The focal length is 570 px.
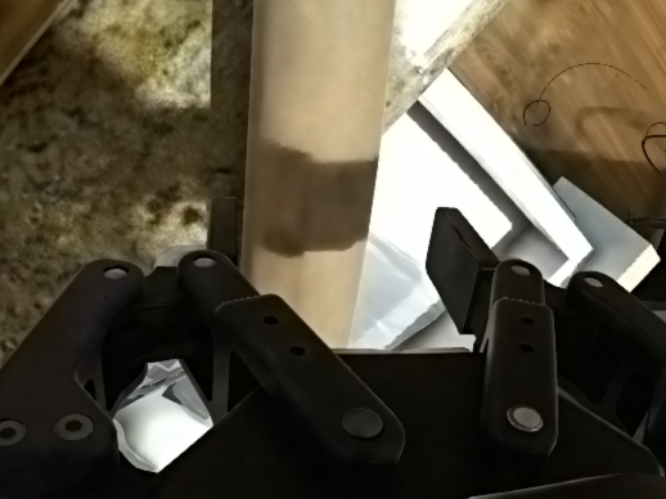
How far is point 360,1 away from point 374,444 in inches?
4.94

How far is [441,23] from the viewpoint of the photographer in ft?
0.67

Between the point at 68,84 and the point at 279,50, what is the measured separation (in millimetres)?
87

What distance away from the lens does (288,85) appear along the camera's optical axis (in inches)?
6.47

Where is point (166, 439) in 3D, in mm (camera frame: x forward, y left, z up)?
(445, 132, -160)

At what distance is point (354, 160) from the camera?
177 millimetres

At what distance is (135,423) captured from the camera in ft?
1.42

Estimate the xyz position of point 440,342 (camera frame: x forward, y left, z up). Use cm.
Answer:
(40.9, -7.9, -6.7)

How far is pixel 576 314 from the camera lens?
0.422ft

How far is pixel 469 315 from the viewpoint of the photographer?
0.15 metres

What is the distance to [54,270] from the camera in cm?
22.4

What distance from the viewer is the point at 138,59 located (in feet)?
0.63

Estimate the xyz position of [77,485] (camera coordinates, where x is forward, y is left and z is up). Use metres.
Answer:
(0.070, 0.034, -0.034)

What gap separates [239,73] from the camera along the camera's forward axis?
201mm
